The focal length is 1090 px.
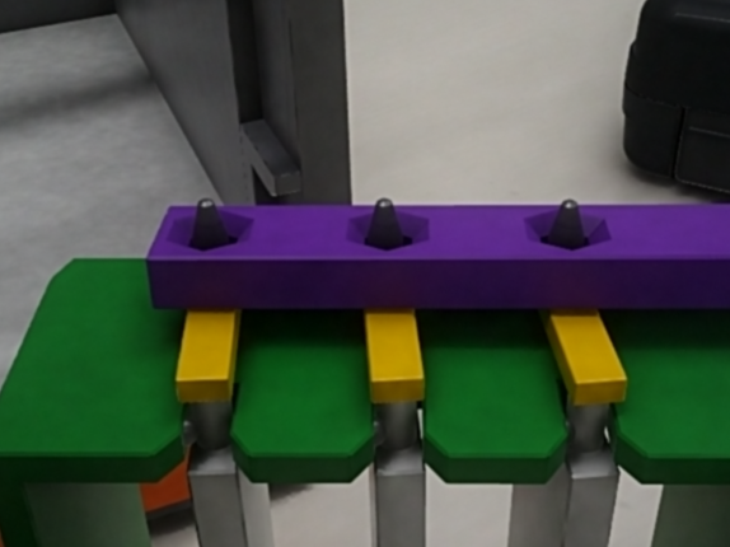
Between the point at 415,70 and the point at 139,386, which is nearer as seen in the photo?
the point at 139,386

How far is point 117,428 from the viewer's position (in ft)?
0.336

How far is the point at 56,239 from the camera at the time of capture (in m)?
0.245

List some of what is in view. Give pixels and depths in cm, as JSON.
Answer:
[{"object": "slim grey block", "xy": [394, 515], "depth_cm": 10.8}]

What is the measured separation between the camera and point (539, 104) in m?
0.387

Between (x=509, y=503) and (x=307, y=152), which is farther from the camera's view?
(x=509, y=503)

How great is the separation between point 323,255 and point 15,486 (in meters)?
0.036

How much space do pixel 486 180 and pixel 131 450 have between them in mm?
259

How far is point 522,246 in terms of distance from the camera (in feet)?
0.351

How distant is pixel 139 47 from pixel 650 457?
0.251 meters

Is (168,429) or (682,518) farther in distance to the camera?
(682,518)

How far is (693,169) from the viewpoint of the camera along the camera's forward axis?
0.329 metres

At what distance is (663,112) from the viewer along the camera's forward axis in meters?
0.325

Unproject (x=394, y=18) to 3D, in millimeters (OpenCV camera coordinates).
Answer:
(12, -104, 450)

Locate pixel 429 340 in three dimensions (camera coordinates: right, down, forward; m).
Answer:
(0.007, 0.007, 0.112)

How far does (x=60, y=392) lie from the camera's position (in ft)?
0.350

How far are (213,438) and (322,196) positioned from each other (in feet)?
0.344

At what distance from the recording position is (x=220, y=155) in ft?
0.797
